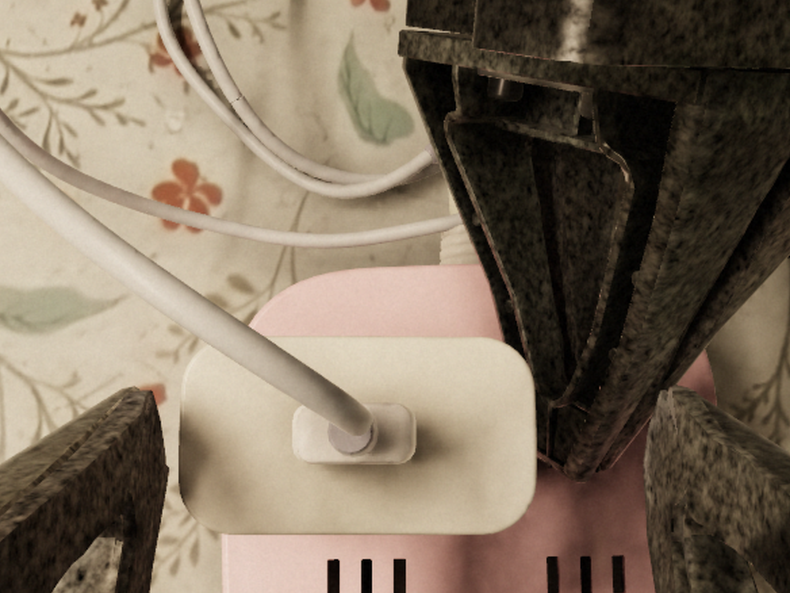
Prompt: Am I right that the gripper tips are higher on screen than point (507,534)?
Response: Yes.

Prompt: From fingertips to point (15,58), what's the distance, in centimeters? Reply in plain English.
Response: I estimate 15.8 cm.

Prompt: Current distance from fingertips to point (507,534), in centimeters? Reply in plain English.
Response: Approximately 6.4 cm.

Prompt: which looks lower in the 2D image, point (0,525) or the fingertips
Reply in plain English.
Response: In the 2D image, point (0,525) appears lower than the fingertips.

